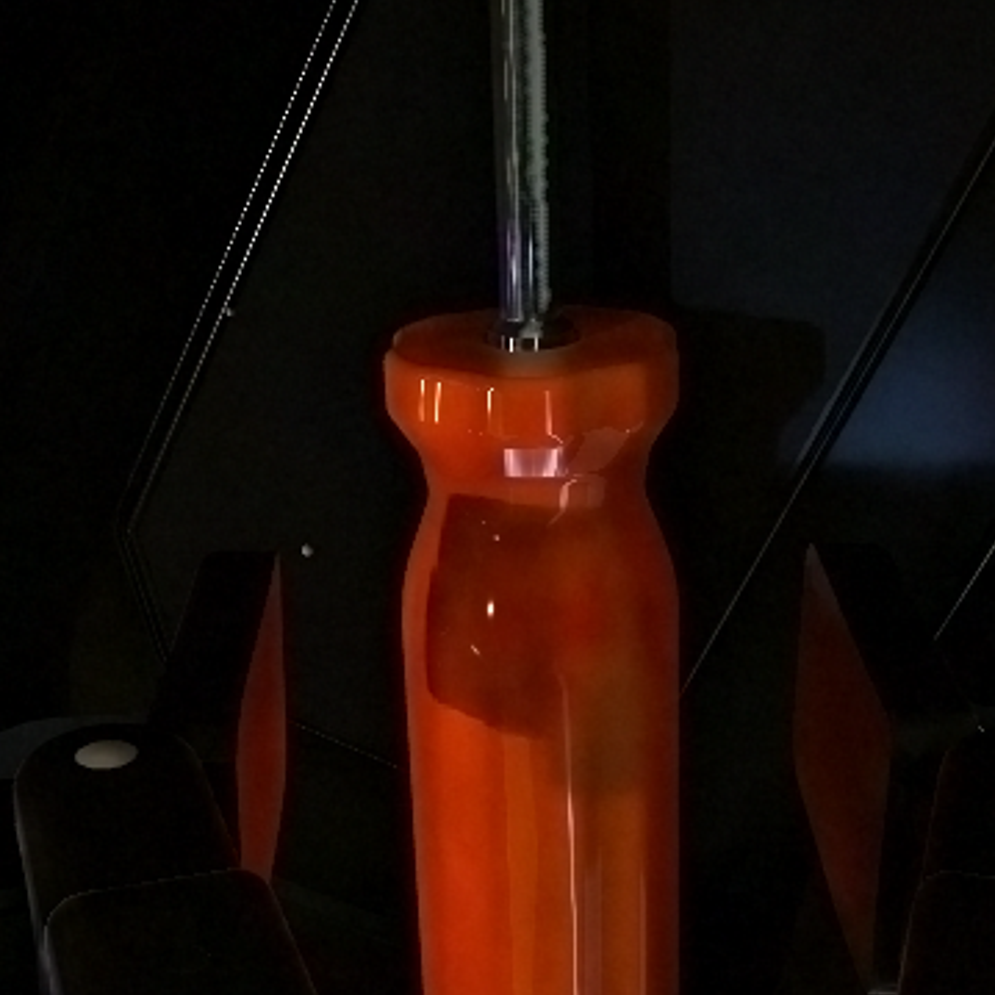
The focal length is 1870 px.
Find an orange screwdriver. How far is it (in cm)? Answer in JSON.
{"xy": [525, 647], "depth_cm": 17.9}
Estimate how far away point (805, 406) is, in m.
0.20
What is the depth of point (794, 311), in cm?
19.3
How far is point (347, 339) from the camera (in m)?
0.20
